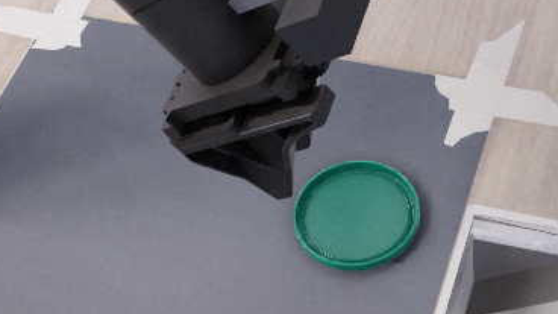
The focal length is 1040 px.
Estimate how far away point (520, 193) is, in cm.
75.6
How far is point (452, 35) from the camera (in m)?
0.849
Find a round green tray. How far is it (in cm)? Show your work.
Position in the image: (355, 196)
Endpoints: (293, 216), (420, 216)
Span in pixels = 420 - 293 = 127 px
True span: about 9.2 cm
Distance = focal length * true span / span in pixels = 1040 * 9.2 / 127 = 75.3 cm
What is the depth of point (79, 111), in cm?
84.3
